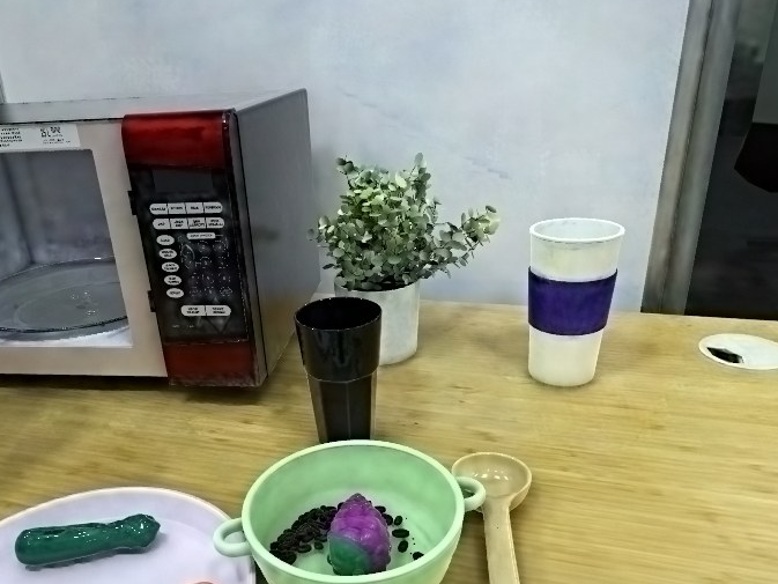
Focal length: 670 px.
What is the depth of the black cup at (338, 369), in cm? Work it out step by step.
Physical size ≈ 6.3 cm
Opposite edges: (306, 372), (378, 366)
Apparent size = sqrt((378 - 306)^2 + (372 - 366)^2) = 72 px
Depth = focal length * physical size / apparent size = 670 * 6.3 / 72 = 58.6 cm
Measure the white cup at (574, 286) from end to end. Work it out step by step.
Physical size ≈ 17.4 cm
Opposite edges: (572, 386), (577, 218)
Apparent size = sqrt((577 - 572)^2 + (386 - 218)^2) = 168 px
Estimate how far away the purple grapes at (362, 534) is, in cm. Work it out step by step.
Physical size ≈ 4.4 cm
Opposite edges: (327, 534), (389, 534)
Apparent size = 389 - 327 = 62 px
Depth = focal length * physical size / apparent size = 670 * 4.4 / 62 = 47.5 cm
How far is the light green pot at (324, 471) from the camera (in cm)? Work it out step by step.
Physical size ≈ 15.3 cm
Opposite edges: (260, 477), (443, 575)
Apparent size = sqrt((443 - 260)^2 + (575 - 477)^2) = 208 px
Depth = focal length * physical size / apparent size = 670 * 15.3 / 208 = 49.3 cm
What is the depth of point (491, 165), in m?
0.899
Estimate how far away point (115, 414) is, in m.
0.714
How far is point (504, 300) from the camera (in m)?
0.970
